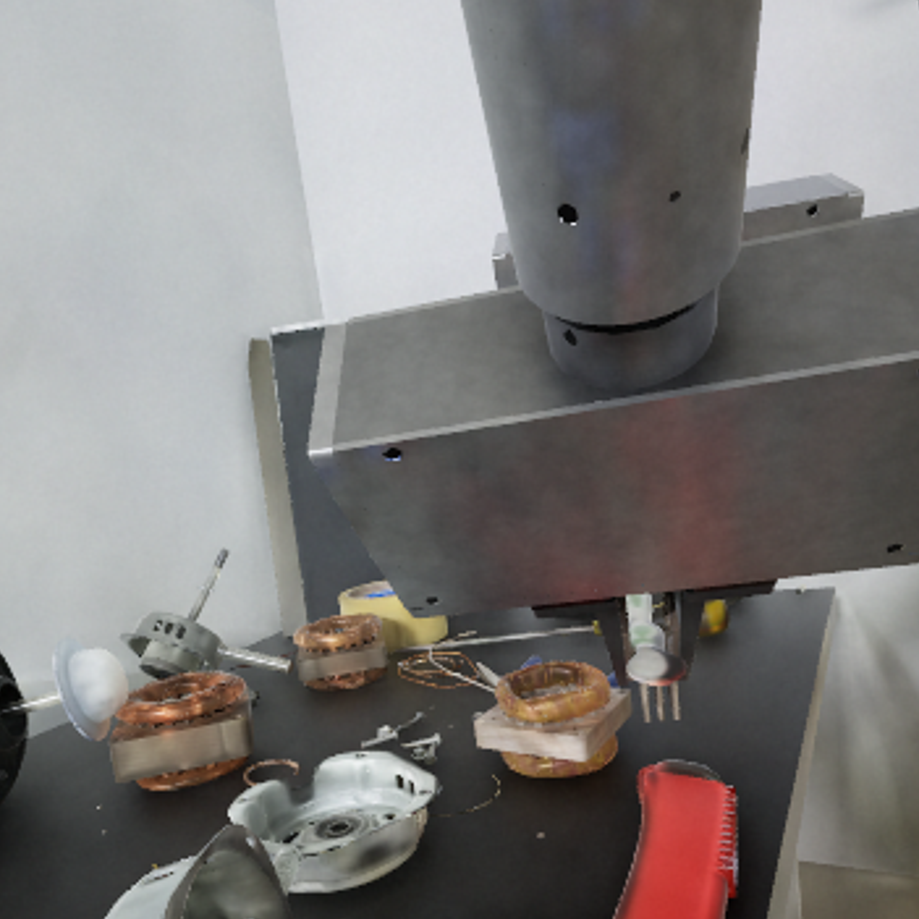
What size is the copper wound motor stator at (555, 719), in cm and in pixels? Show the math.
True span ≈ 7.2 cm
Edges: (497, 684), (615, 755)
Span in pixels = √((615 − 497)² + (755 − 684)²) = 138 px
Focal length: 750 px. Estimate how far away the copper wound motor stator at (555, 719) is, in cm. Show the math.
Distance from the camera = focal length × true span / span in pixels = 750 × 7.2 / 138 = 39.1 cm
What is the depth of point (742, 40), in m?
0.10
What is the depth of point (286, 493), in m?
0.81
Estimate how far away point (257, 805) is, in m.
0.35
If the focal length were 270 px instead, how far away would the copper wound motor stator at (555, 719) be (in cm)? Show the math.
Distance from the camera = focal length × true span / span in pixels = 270 × 7.2 / 138 = 14.1 cm
